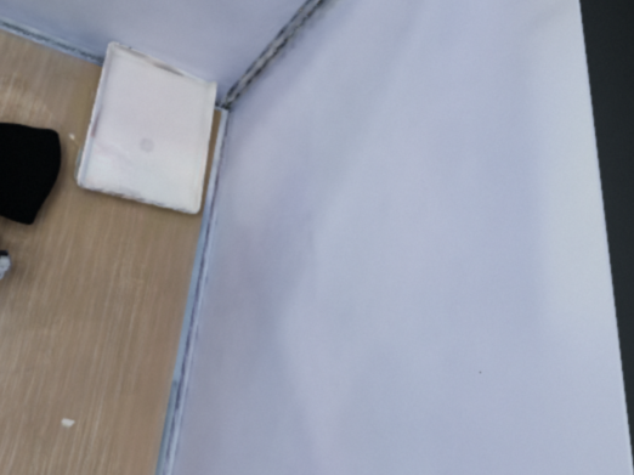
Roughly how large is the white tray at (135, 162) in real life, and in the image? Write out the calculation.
True span ≈ 29.0 cm
Opposite edges: (92, 113), (208, 140)
Apparent span = √((208 − 92)² + (140 − 113)²) = 119 px
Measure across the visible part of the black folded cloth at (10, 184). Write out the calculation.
True span ≈ 21.0 cm
Opposite edges: (8, 218), (15, 123)
Apparent span = √((15 − 8)² + (218 − 123)²) = 95 px
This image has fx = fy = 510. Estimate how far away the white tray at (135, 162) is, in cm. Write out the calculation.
Depth = focal length × true span ÷ apparent span = 510 × 29.0 ÷ 119 = 124.3 cm
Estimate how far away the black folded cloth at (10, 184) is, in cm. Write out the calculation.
Depth = focal length × true span ÷ apparent span = 510 × 21.0 ÷ 95 = 112.7 cm
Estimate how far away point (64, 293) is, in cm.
109.2
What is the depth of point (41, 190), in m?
1.075
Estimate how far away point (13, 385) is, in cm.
100.4
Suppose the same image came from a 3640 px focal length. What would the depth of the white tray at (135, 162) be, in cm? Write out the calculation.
Depth = focal length × true span ÷ apparent span = 3640 × 29.0 ÷ 119 = 887.1 cm
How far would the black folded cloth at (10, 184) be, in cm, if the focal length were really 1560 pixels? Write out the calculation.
Depth = focal length × true span ÷ apparent span = 1560 × 21.0 ÷ 95 = 344.8 cm
